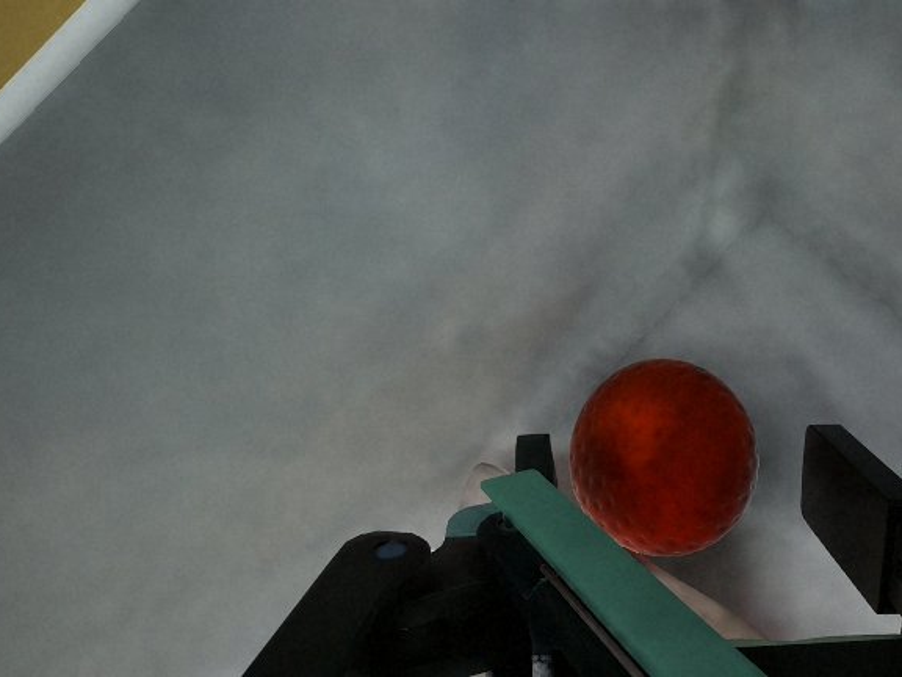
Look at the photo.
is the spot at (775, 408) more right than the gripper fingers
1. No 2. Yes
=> 2.
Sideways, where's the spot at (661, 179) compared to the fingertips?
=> Left: 0.1 cm
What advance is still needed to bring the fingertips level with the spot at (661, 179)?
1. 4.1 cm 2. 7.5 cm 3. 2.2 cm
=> 3.
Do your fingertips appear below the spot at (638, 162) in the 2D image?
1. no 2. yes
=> 2.
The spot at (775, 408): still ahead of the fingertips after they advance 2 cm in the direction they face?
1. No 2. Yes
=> 2.
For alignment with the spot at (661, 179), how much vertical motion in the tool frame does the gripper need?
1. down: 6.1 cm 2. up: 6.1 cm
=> 2.
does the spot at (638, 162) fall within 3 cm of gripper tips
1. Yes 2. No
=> 2.
